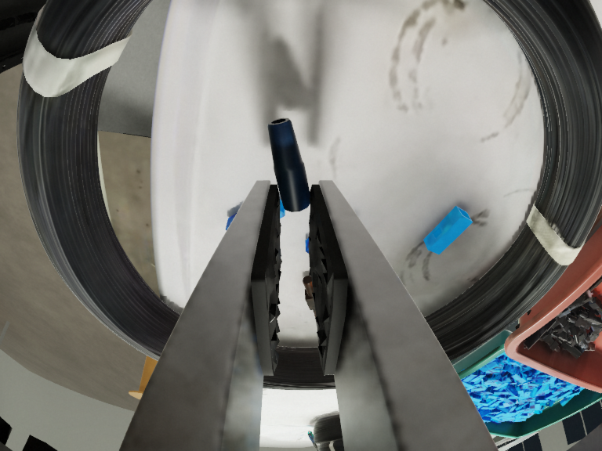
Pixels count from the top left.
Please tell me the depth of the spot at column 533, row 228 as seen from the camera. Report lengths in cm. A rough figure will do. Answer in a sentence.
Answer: As far as I can tell, the spot at column 533, row 228 is 12 centimetres from the camera.
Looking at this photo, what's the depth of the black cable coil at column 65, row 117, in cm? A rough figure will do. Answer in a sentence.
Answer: The z-distance from the camera to the black cable coil at column 65, row 117 is 6 centimetres.
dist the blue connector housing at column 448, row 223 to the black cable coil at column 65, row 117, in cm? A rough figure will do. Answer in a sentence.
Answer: The segment joining the blue connector housing at column 448, row 223 and the black cable coil at column 65, row 117 has a length of 16 centimetres.
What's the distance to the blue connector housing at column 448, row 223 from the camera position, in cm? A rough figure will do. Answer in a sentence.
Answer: The blue connector housing at column 448, row 223 sits 13 centimetres from the camera.
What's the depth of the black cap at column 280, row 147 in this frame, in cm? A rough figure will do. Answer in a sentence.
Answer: The estimated depth of the black cap at column 280, row 147 from the camera is 7 centimetres.
